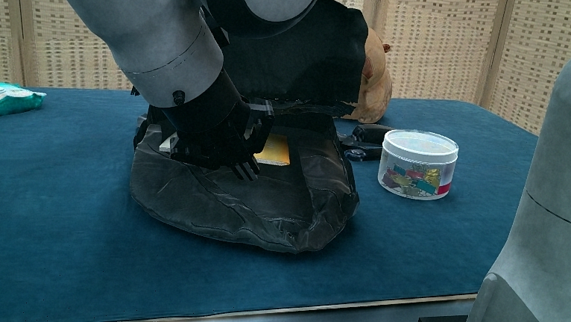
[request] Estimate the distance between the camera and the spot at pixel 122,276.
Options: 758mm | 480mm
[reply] 480mm
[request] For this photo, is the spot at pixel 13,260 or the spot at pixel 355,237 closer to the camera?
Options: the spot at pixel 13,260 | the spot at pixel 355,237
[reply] the spot at pixel 13,260
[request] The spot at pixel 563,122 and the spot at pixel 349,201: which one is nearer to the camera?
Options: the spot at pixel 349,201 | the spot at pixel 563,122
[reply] the spot at pixel 563,122
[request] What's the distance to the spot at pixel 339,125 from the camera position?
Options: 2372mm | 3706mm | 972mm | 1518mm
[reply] 972mm
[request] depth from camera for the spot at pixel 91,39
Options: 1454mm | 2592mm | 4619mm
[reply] 1454mm
